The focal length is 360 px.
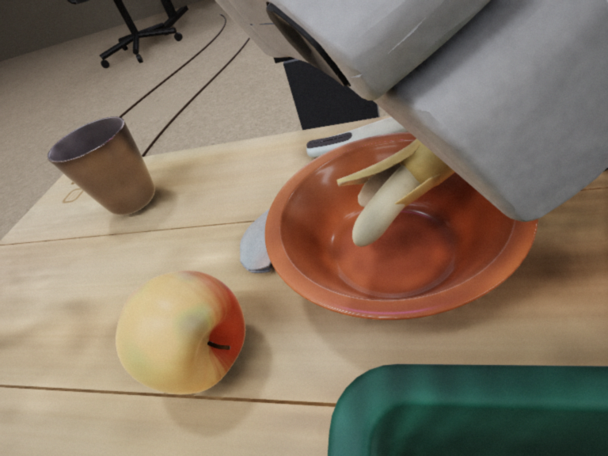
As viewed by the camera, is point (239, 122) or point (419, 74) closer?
point (419, 74)

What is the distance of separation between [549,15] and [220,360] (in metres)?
0.21

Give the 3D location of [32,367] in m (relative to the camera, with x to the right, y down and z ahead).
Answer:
(-0.206, 0.106, 0.274)

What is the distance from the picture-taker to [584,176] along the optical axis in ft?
0.37

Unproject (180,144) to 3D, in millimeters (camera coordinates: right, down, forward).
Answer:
(-518, -349, 1514)

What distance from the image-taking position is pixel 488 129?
94 millimetres

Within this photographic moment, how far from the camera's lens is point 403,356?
208 mm

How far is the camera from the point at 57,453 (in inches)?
8.70

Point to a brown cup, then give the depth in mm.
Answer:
(117, 165), 339 mm

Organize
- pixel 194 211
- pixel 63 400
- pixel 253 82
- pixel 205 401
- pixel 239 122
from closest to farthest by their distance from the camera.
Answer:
1. pixel 205 401
2. pixel 63 400
3. pixel 194 211
4. pixel 239 122
5. pixel 253 82

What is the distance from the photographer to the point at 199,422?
21.2 centimetres

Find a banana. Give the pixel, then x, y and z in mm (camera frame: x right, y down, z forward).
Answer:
(426,172), at (73, -33, 216)

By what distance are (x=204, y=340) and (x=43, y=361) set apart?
164 millimetres

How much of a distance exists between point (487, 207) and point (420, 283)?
0.208 ft

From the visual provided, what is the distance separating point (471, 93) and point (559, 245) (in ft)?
0.63

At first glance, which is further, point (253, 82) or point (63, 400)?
point (253, 82)

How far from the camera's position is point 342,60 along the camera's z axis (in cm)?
8.1

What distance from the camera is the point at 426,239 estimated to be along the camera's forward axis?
10.20 inches

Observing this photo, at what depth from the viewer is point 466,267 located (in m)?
0.21
